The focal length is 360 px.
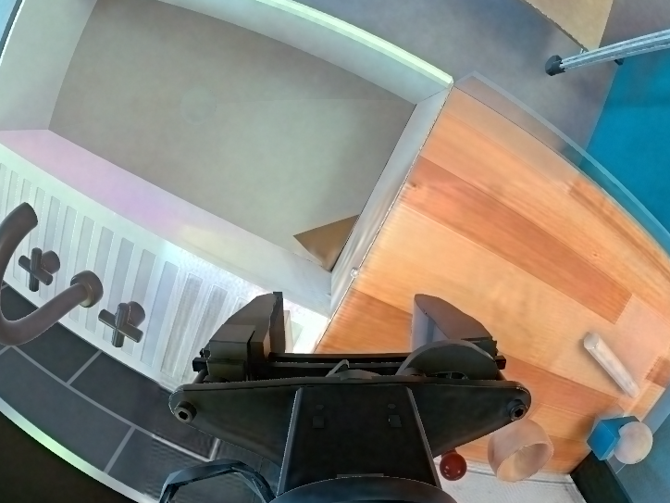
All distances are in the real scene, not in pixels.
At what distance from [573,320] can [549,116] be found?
2.170 feet

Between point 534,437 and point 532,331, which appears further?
point 532,331

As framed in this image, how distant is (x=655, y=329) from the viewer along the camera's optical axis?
23.5 cm

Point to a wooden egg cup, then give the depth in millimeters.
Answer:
(521, 444), 194 millimeters

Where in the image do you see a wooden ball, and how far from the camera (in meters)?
[635,433], 0.207 meters

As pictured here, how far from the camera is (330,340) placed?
0.23 meters

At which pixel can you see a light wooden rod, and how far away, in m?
(628, 381), 0.232 m

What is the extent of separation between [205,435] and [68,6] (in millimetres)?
389

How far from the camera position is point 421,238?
0.21 m

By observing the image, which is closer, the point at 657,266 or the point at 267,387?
the point at 267,387

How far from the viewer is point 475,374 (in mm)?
92

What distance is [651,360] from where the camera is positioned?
0.25 metres

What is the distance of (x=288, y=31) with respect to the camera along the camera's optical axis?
0.22m

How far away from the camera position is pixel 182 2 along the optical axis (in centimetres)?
22.7

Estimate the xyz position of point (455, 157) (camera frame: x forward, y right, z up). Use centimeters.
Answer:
(19.7, 7.1, 5.5)

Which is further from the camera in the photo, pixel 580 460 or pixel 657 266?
pixel 580 460

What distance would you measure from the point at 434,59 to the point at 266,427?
76.1 centimetres

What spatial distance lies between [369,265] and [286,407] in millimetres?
139

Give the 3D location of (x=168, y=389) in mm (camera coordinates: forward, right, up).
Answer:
(244, -130, -108)

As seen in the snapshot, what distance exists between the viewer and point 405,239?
0.21 metres
